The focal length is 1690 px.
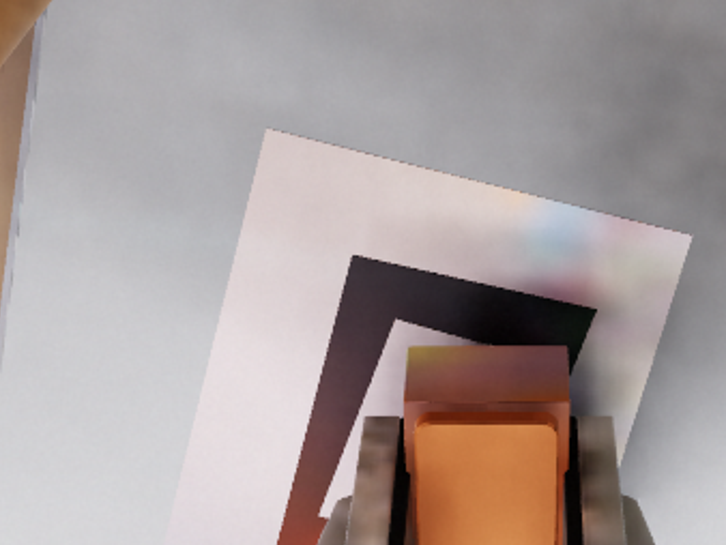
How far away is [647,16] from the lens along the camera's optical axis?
0.154m

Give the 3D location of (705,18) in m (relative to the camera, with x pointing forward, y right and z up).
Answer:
(0.153, 0.031, 0.023)

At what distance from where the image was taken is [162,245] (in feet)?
0.560

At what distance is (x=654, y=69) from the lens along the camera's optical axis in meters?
0.156

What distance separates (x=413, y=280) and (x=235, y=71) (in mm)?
27

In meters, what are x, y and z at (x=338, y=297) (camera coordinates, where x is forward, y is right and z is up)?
(0.172, -0.002, -0.003)

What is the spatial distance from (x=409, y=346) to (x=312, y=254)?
0.046 ft

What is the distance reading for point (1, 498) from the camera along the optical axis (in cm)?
18.9

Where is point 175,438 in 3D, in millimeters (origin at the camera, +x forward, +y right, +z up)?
(183, -20, -18)

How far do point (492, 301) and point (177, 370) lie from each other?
3.4 centimetres

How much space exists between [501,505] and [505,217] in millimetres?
28

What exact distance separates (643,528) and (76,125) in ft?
0.216

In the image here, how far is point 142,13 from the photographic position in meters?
0.158

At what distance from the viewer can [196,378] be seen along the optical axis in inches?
7.03

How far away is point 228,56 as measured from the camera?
0.524ft

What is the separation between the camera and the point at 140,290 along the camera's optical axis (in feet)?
0.569

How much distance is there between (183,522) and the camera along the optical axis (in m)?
0.188

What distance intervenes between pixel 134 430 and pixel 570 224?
5.3 cm
